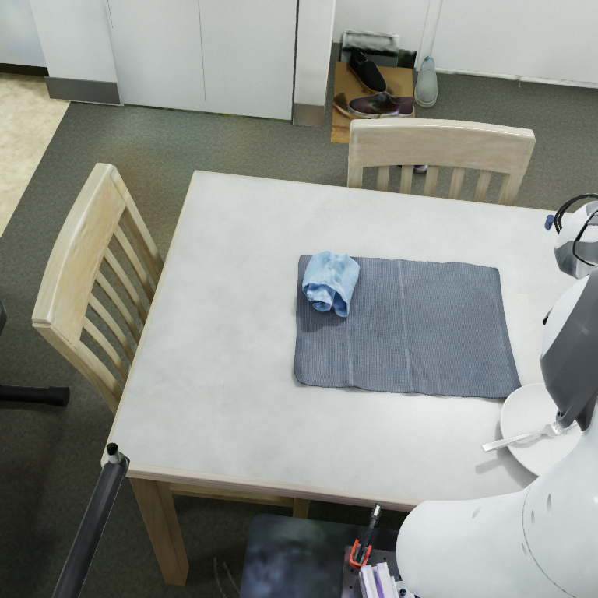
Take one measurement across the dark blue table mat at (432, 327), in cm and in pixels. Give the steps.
Real size ≈ 42.5 cm
Endpoints: (295, 320), (508, 332)
Apparent size = √((508 − 295)² + (332 − 320)²) = 213 px
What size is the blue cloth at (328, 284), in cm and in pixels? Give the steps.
Real size ≈ 12.2 cm
Endpoints: (322, 311), (336, 254)
Apparent size = √((336 − 322)² + (311 − 254)²) = 59 px
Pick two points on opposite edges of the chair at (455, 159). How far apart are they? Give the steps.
Real size ≈ 42.5 cm
Endpoints: (348, 147), (527, 168)
Apparent size = √((527 − 348)² + (168 − 147)²) = 180 px
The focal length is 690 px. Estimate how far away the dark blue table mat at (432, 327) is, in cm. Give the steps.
Distance from the camera = focal length × real size ÷ apparent size = 690 × 42.5 ÷ 213 = 137.7 cm
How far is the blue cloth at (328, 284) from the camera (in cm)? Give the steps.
Distance from the camera = focal length × real size ÷ apparent size = 690 × 12.2 ÷ 59 = 142.7 cm
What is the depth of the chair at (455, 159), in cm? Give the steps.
Distance from the camera = focal length × real size ÷ apparent size = 690 × 42.5 ÷ 180 = 162.9 cm
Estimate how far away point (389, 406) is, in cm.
125.6
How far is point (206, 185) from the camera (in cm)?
160.5
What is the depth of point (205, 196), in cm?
158.2
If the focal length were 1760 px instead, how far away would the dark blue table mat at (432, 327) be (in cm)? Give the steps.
Distance from the camera = focal length × real size ÷ apparent size = 1760 × 42.5 ÷ 213 = 351.2 cm
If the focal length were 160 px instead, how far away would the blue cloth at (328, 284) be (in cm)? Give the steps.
Distance from the camera = focal length × real size ÷ apparent size = 160 × 12.2 ÷ 59 = 33.1 cm
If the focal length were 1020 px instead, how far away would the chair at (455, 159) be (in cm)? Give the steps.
Distance from the camera = focal length × real size ÷ apparent size = 1020 × 42.5 ÷ 180 = 240.8 cm
